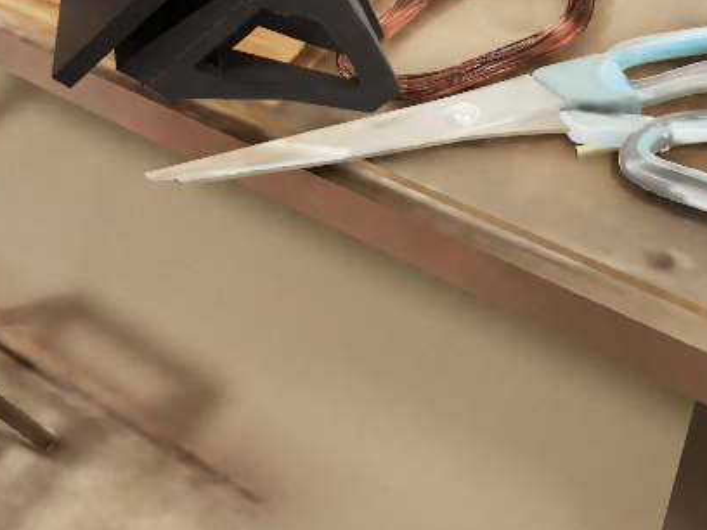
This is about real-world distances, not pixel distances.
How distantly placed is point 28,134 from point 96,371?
51.2cm

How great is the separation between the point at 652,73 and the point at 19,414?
103.2 cm

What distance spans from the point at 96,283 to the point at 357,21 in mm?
1202

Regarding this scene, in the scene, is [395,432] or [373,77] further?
[395,432]

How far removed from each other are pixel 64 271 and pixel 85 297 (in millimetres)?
66

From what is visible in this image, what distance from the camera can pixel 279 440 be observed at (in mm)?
1208

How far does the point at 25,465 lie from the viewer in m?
1.259

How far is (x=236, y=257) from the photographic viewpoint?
139.1 cm

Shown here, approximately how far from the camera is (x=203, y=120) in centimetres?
39.8

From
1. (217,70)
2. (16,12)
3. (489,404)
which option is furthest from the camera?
(489,404)

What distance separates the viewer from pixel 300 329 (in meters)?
1.298

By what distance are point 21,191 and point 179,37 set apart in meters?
1.376

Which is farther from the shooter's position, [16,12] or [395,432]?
[395,432]

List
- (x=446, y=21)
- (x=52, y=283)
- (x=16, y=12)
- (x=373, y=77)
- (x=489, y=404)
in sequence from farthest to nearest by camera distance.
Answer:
1. (x=52, y=283)
2. (x=489, y=404)
3. (x=16, y=12)
4. (x=446, y=21)
5. (x=373, y=77)

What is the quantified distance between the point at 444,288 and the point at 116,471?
492 millimetres

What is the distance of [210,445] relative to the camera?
1.223 meters

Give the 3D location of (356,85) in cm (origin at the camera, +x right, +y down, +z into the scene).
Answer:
(0.1, -5.8, 30.7)

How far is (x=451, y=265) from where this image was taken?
1.179 feet

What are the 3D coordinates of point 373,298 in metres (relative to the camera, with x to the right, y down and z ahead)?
(0.028, 0.047, 1.304)

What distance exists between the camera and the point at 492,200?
340 mm

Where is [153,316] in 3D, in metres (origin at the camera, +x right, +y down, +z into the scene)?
(-0.284, 0.073, 1.358)

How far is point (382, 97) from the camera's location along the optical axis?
12.32 inches

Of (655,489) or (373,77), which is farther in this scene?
(655,489)
